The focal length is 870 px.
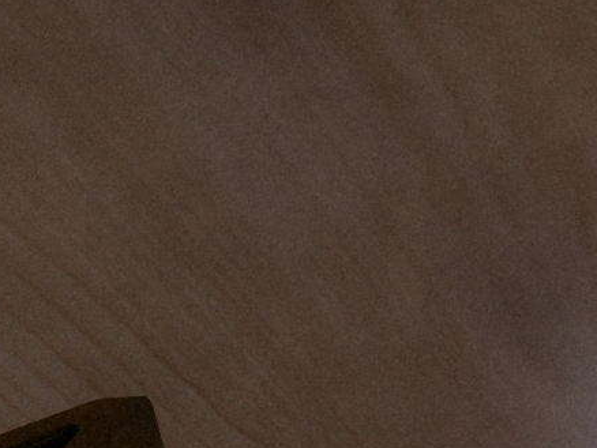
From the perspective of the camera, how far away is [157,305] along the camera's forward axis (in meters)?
0.185

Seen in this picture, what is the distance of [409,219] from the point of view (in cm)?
16.9

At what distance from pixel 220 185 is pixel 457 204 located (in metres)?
0.046

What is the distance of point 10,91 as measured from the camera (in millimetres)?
159

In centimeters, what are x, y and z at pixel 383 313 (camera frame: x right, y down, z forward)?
(1.8, 1.9, 18.2)

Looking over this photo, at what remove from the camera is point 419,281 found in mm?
177

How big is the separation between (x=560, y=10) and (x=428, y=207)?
0.045 meters

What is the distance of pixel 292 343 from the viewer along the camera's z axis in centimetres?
18.9

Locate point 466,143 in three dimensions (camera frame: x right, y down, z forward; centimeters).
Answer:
(3.1, -1.5, 15.9)

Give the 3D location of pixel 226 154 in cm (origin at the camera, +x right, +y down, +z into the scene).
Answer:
(-1.3, -1.3, 16.4)

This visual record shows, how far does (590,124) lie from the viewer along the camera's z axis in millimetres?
155

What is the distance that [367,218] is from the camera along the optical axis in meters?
0.169

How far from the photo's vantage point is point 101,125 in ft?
0.532

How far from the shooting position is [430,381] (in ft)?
0.631

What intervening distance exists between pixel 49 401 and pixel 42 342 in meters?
0.018
